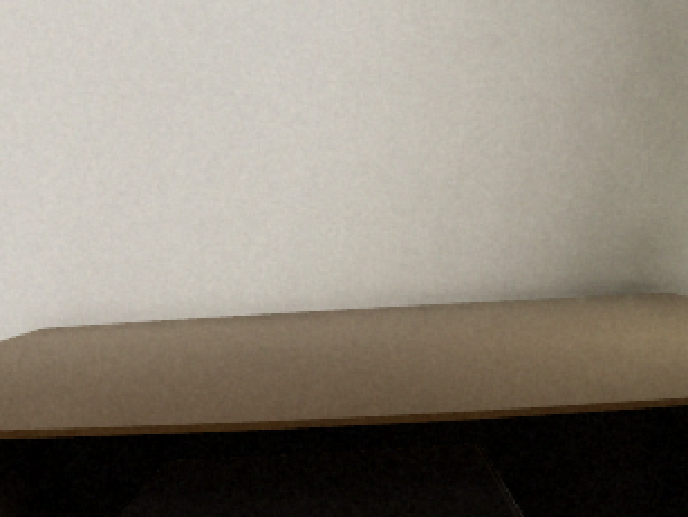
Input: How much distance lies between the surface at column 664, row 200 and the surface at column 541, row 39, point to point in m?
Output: roughly 0.076m
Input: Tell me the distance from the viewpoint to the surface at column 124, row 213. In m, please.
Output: roughly 0.321m
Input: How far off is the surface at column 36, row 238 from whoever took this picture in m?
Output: roughly 0.323m
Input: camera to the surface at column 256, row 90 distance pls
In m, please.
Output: roughly 0.317m
